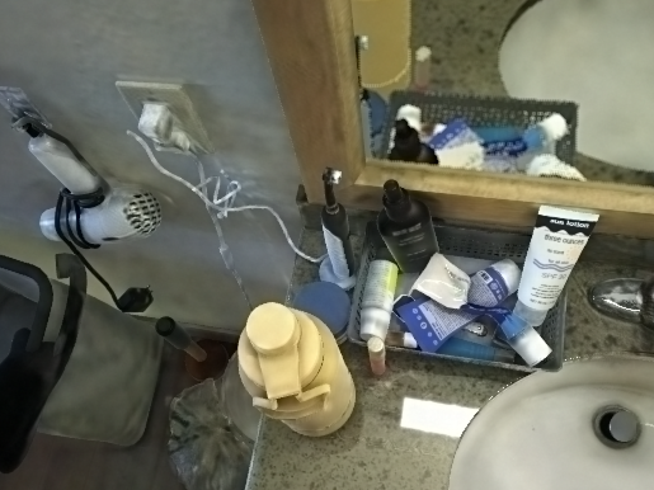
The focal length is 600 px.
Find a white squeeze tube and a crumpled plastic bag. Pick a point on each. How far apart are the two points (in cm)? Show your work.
White squeeze tube: at (560, 234), depth ≈ 62.4 cm
Crumpled plastic bag: at (194, 428), depth ≈ 147.0 cm
Gap across the image ≈ 66.7 cm
Depth gap = 147.0 − 62.4 = 84.6 cm
Distance = √(gap across the image² + depth gap²) = √(66.7² + 84.6²) = 107.7 cm
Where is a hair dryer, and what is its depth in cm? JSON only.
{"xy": [86, 211], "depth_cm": 80.7}
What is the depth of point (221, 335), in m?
1.564
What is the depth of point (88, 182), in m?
0.767
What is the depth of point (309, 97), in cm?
52.2
